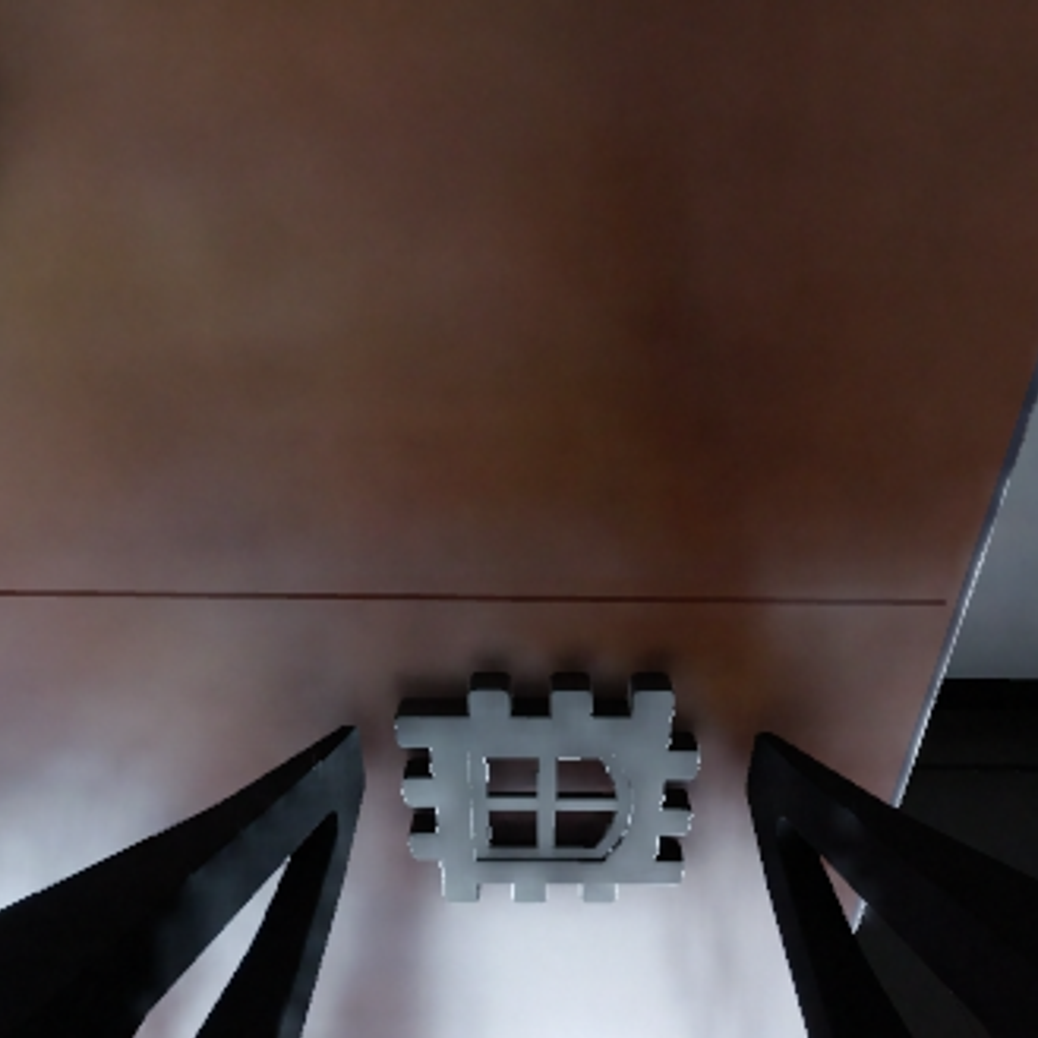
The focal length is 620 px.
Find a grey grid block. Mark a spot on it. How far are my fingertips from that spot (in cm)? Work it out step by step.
Where the fingertips would meet: pixel (556, 758), depth ≈ 11.5 cm
Grey grid block: pixel (547, 724), depth ≈ 10.7 cm
Forward = object depth - fingertip depth = 10.7 - 11.5 = -0.8 cm
Right of the fingertips ≈ -0.2 cm
Down from the fingertips ≈ -0.8 cm
Distance = √(forward² + right² + down²) = √((-0.8)² + (-0.2)² + (-0.8)²) = 1.1 cm
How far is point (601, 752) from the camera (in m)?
0.111
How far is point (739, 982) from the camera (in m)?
0.147
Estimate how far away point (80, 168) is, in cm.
7.7
